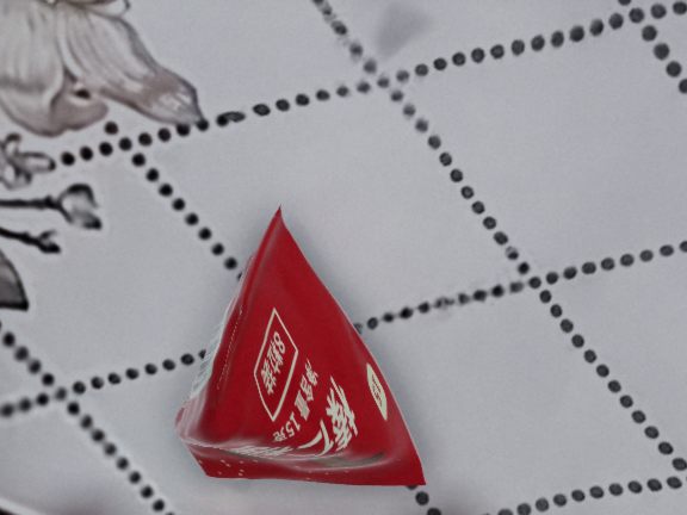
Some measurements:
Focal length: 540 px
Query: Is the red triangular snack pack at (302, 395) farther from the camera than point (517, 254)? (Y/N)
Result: N
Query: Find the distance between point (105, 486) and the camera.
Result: Point (105, 486) has a depth from the camera of 14.1 centimeters.
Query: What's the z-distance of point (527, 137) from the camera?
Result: From the viewpoint of this photo, point (527, 137) is 13.6 centimeters away.
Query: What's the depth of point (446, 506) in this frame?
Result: From the look of it, point (446, 506) is 14.2 centimeters from the camera.
